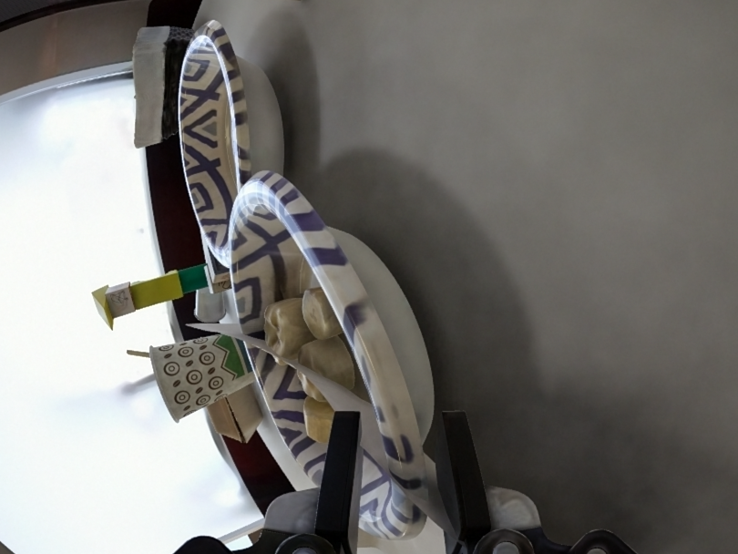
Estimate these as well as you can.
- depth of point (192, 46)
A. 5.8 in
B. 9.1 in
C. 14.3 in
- A
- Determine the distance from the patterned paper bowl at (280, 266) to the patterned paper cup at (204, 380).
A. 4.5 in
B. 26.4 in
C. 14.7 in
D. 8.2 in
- D
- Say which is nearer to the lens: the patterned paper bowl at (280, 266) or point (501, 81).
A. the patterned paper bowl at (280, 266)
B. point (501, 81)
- B
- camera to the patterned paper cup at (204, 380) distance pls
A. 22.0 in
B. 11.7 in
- B
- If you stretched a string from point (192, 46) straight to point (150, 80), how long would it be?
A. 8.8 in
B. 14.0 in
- A
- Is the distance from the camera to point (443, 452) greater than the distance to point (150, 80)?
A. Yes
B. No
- B
